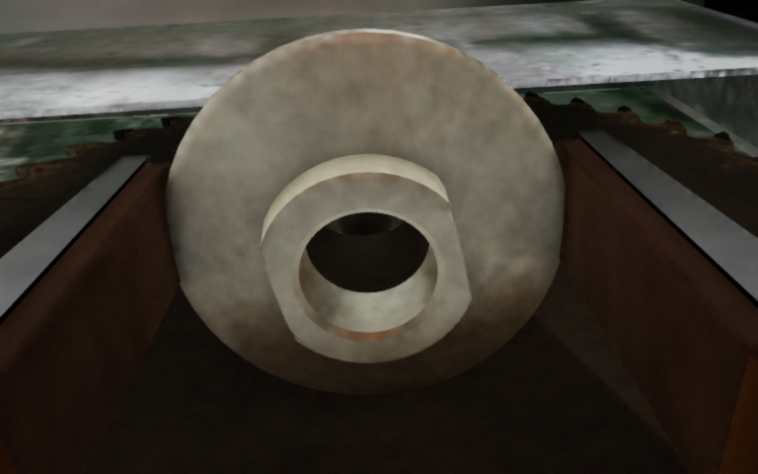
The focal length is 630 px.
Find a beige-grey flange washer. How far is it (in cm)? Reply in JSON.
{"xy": [242, 248], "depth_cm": 7.8}
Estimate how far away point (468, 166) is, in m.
0.074
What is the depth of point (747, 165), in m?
0.186
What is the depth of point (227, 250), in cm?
7.9
